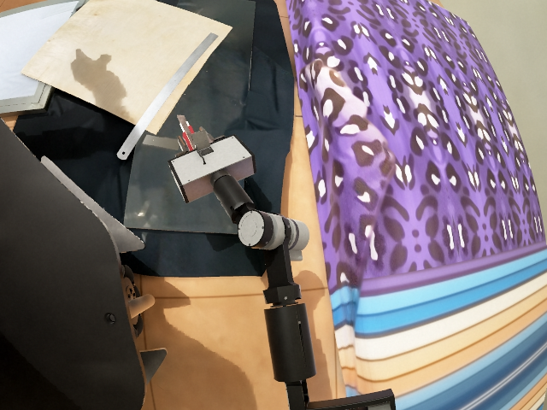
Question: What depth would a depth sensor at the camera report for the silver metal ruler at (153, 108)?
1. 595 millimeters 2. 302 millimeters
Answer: 1

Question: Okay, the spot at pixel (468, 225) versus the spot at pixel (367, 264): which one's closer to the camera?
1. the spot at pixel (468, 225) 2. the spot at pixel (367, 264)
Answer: 2

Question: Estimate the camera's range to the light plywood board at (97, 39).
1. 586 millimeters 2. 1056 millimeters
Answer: 1

